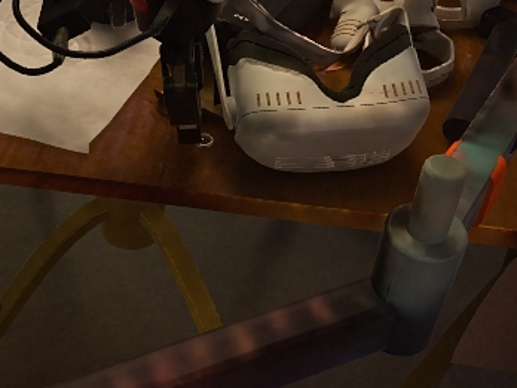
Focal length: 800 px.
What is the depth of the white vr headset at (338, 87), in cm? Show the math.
Actual size ≈ 18.5 cm
Edge pixels: (215, 75), (429, 97)
Size in the image = √((429 - 215)² + (97 - 75)²) = 215 px
Depth = focal length × actual size / size in the image = 800 × 18.5 / 215 = 68.8 cm
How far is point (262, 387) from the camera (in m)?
0.284
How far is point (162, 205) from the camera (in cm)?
143.6
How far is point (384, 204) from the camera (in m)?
0.703
